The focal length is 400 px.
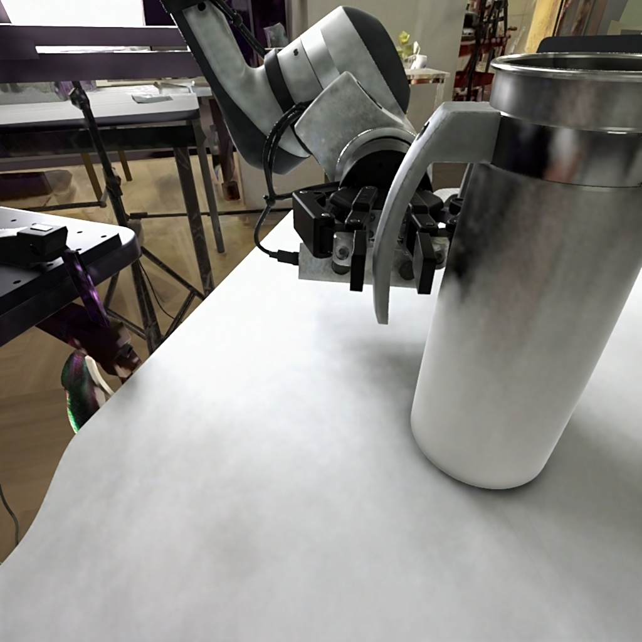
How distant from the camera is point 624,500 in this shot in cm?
25.1

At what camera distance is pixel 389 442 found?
0.945 ft

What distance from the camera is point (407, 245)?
0.866 feet

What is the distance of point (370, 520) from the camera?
24.3cm

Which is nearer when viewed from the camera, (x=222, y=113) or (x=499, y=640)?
(x=499, y=640)

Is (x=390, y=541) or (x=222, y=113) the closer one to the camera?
(x=390, y=541)

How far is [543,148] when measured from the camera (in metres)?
0.15

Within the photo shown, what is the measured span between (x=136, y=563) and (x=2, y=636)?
6.5 centimetres

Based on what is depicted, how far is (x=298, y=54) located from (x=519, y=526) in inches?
16.30

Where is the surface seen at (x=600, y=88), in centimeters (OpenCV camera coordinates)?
(9.2, -7.7, 13.1)

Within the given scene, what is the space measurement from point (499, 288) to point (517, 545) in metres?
0.16

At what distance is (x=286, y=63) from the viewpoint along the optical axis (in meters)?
0.37

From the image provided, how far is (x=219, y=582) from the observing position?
0.715 ft

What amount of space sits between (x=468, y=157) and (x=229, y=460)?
0.24 metres

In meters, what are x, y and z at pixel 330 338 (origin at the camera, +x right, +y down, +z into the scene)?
(0.009, 0.017, 0.382)

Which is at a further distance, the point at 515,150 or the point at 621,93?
the point at 515,150

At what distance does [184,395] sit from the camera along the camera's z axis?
327 mm

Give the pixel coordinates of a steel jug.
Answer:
(503, 296)
